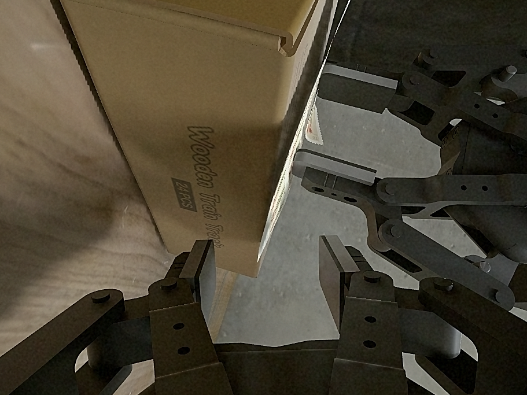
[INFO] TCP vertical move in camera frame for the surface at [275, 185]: up
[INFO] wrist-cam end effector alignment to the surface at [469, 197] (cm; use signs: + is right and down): 8.7, -2.4
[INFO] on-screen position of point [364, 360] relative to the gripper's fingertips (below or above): below
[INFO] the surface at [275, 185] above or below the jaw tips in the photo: above
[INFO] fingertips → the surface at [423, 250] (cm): 6.7
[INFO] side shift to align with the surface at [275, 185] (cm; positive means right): 0.4
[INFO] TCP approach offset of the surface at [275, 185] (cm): 2.2
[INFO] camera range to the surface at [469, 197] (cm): 16.4
